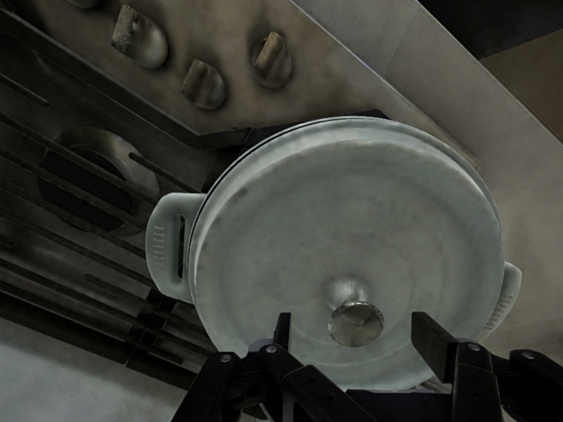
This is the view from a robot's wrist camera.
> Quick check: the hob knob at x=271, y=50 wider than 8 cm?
No.
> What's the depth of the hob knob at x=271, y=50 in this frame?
Approx. 22.8 cm.
